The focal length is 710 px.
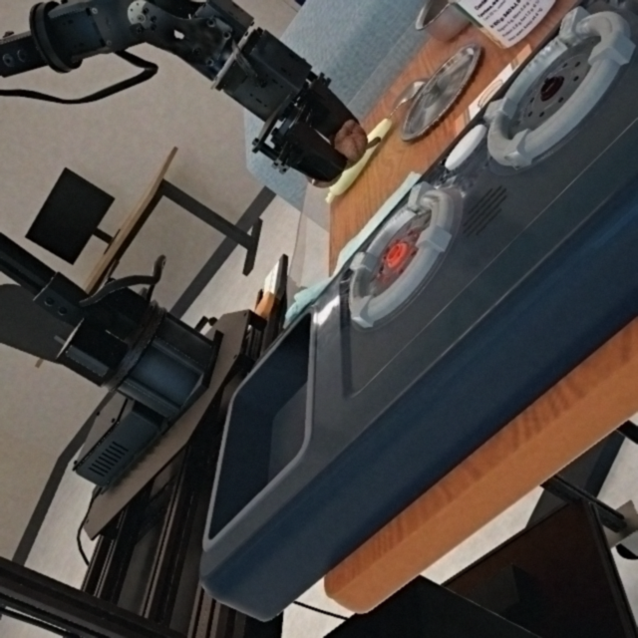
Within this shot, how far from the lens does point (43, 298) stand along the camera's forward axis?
64.4 centimetres

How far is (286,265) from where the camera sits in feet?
2.549

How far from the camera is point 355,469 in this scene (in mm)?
317

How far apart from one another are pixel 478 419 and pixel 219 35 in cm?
32.3

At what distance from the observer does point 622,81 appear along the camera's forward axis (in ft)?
0.952

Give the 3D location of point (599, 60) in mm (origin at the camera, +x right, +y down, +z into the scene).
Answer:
(118, -109, 298)

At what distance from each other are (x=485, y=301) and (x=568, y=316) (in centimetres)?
3.2

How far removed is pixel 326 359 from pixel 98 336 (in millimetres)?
325

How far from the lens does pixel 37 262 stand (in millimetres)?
643

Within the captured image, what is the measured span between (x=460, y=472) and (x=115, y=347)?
0.423m

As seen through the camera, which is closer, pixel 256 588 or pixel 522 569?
pixel 256 588

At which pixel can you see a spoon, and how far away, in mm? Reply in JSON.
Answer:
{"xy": [378, 131], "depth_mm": 682}

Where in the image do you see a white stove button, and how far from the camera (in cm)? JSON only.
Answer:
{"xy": [476, 136], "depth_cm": 38.0}

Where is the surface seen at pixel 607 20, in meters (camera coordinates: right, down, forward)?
(0.128, -0.132, 0.313)

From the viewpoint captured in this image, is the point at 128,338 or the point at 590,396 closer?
the point at 590,396

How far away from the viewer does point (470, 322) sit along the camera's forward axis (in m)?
0.285

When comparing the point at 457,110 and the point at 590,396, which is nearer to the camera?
the point at 590,396

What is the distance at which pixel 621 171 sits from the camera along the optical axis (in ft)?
0.828

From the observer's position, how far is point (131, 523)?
2.526 ft

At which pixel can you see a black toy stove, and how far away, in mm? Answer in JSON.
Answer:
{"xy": [449, 291], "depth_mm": 319}

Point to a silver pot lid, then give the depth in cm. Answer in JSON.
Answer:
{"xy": [455, 76], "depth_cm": 59.7}
